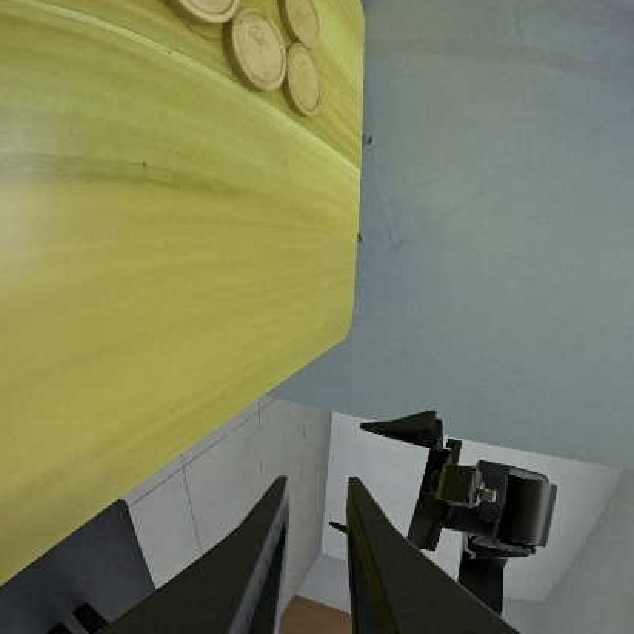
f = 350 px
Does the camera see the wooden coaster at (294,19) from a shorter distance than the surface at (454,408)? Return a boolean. true
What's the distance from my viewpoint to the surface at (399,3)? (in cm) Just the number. 41.1
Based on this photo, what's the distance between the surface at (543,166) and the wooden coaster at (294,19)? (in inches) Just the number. 15.8
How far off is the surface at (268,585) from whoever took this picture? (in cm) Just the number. 7.2
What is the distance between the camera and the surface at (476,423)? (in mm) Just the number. 512
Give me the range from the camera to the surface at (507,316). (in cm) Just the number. 47.2
